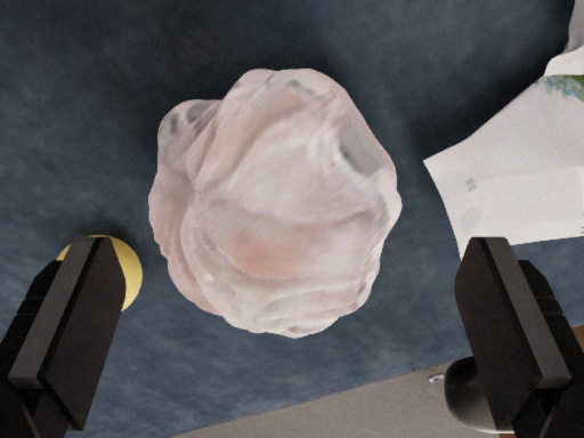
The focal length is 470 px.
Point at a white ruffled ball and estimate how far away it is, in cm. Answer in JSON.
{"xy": [283, 155], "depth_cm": 16.7}
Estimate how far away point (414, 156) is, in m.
0.256
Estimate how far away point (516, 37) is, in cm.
21.1
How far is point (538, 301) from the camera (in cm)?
9.9
